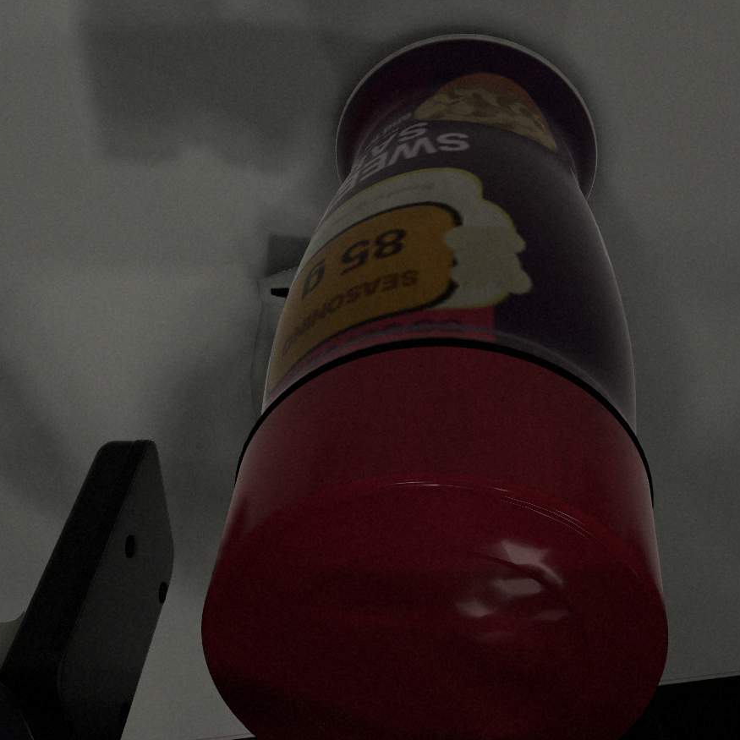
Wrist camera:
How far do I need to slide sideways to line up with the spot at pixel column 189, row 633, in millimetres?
left by 74 mm

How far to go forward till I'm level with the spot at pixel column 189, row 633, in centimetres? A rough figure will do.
8 cm

